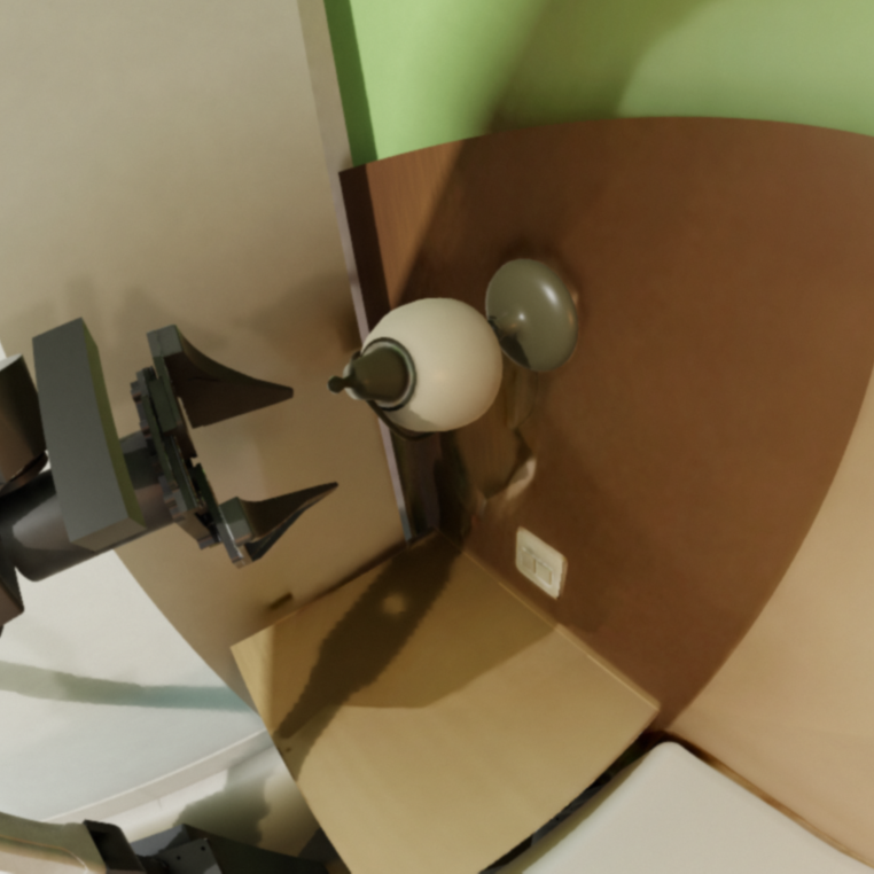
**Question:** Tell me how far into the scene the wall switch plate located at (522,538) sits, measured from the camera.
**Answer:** 55.2 cm

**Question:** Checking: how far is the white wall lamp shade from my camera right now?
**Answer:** 30.5 cm

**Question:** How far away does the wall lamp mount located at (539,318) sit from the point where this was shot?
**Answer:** 35.6 cm

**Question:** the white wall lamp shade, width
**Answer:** 10.7 cm

